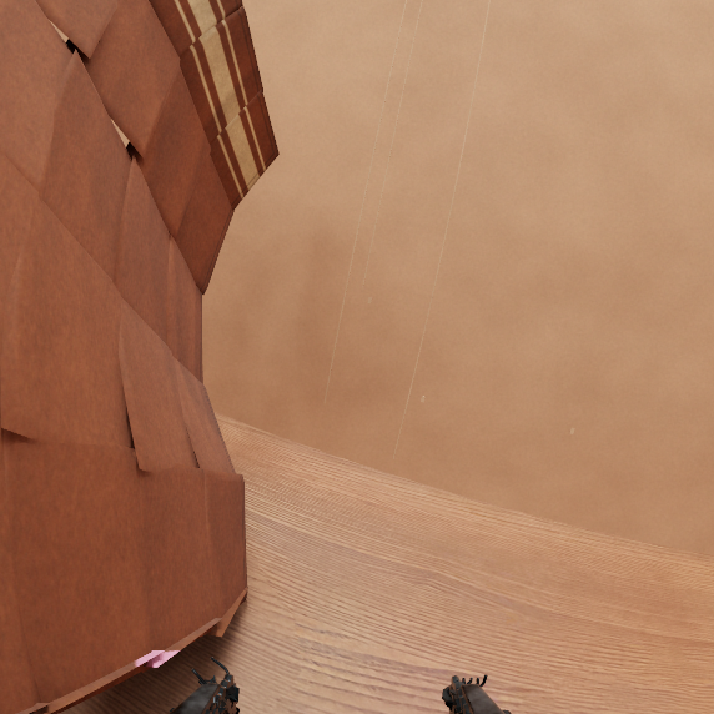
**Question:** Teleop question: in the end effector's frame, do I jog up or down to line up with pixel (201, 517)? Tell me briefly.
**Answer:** It's down in the gripper's frame.

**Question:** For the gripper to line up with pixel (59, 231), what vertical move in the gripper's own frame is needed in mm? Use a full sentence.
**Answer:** On the wrist cam picture, pixel (59, 231) is away from where the fingers aim, vertically, by 95 millimetres up.

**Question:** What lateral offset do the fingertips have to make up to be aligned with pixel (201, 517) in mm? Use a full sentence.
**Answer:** In the left-right direction, pixel (201, 517) is displaced from the claw by 81 millimetres to the left.

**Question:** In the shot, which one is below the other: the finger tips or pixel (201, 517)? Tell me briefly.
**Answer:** The finger tips appear below pixel (201, 517) in the shot.

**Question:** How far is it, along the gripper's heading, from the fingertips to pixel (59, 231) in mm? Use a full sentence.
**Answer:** Measured along the approach axis, the fingertips are short of pixel (59, 231) by 87 millimetres.

